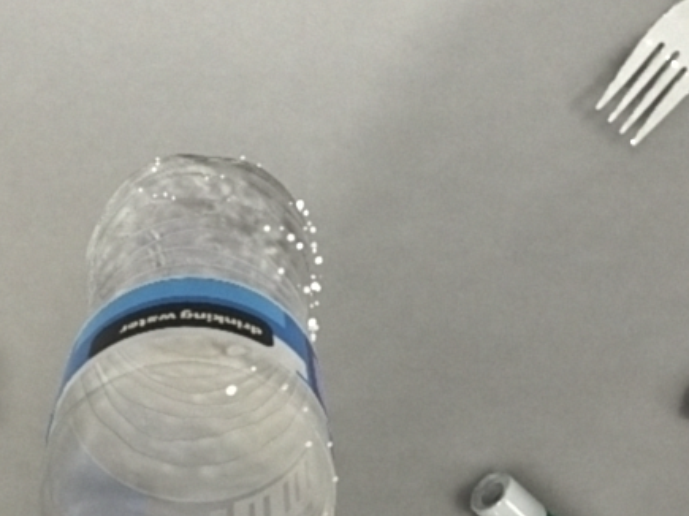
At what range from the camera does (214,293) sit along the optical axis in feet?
0.755

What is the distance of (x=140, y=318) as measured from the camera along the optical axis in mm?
219

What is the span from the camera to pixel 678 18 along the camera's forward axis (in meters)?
0.327

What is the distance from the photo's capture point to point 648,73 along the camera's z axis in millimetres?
330

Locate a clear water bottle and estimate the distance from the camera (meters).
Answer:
[198,502], 0.176 meters

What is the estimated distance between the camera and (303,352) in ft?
0.763
